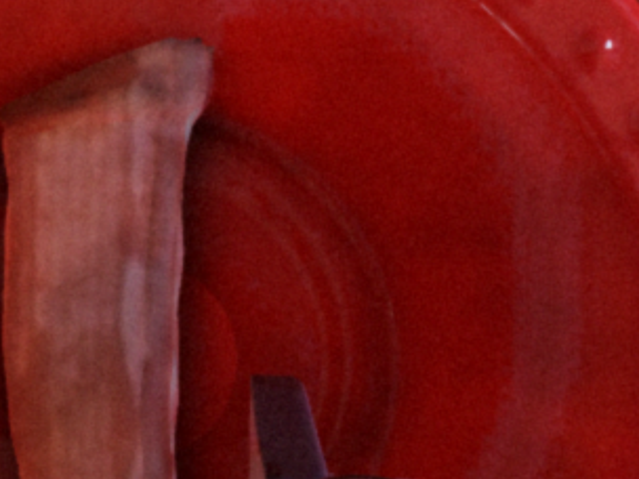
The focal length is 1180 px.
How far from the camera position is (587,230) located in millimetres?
141

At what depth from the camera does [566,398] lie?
151 millimetres

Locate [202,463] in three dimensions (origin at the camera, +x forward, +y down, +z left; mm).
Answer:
(178, 33, 18)

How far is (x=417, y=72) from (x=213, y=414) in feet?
0.205

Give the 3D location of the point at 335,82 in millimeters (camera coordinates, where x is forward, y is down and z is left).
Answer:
(158, -21, -2)

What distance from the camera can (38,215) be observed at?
156 millimetres

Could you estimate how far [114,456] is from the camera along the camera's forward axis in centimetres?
16.4

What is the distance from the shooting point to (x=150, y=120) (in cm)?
15.6

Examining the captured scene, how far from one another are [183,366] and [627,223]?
7.1 cm

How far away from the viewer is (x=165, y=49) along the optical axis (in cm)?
15.8

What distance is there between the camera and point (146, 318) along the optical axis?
16.2 centimetres

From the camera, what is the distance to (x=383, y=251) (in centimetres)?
17.6

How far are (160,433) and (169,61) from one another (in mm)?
52
